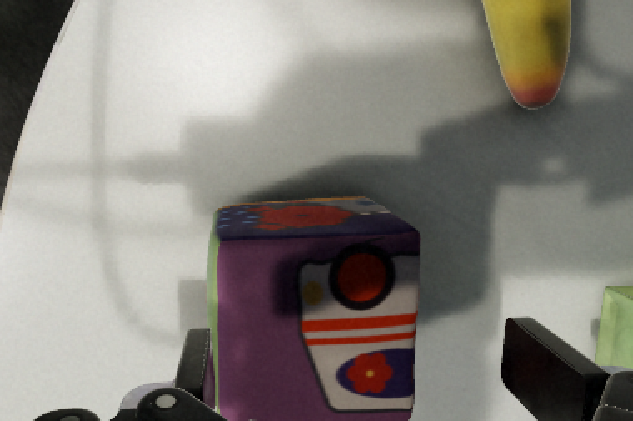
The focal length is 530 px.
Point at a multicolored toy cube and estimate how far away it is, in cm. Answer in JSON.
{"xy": [287, 355], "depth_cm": 19.3}
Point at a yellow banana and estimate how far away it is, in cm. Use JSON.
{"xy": [522, 2], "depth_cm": 21.4}
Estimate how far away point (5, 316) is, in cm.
27.8
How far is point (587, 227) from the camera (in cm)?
26.7
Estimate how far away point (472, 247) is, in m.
0.269
